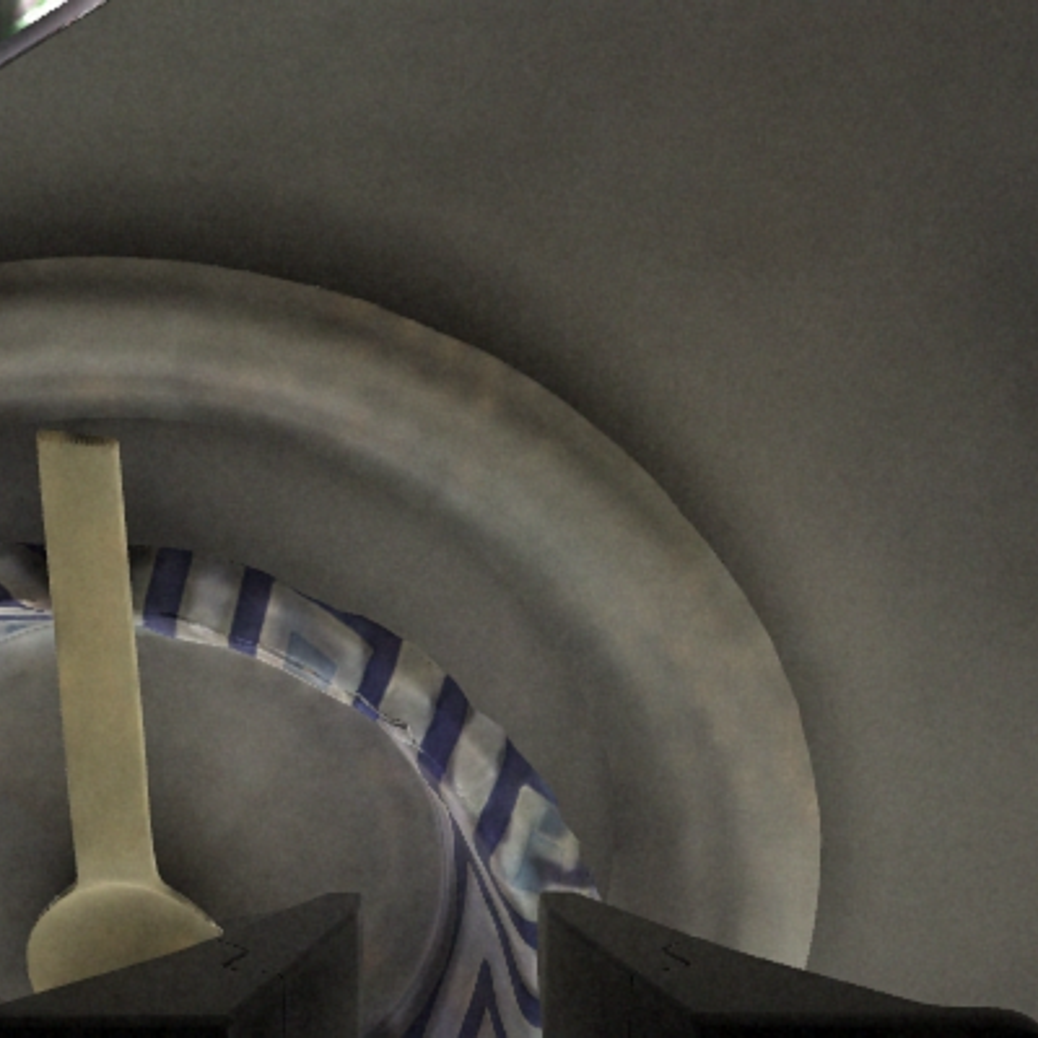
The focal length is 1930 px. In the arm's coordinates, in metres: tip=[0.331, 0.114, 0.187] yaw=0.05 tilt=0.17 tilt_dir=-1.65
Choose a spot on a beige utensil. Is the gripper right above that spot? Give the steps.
Beige utensil: pixel (86, 556)
Spot straight below the gripper: (458, 524)
Error right in the picture ≈ -0.049 m
Error up in the picture ≈ 0.017 m
Picture right, in the arm's axes = (cos(yaw), sin(yaw)) = (cos(0.05), sin(0.05)) = (0.999, 0.050)
Picture up, in the arm's axes = (-sin(yaw), cos(yaw)) = (-0.050, 0.999)
Move = error right × picture right + error up × picture up = -0.049 × (0.999, 0.050) + 0.017 × (-0.050, 0.999) = (-0.050, 0.015) m
Goal = tip + move = (0.331, 0.114) + (-0.050, 0.015) = (0.281, 0.129) m
Length of the move = √((-0.050)² + 0.015²) = 0.052 m
Lined up (within 0.02 m)? 0.052 ≥ 0.02, so no
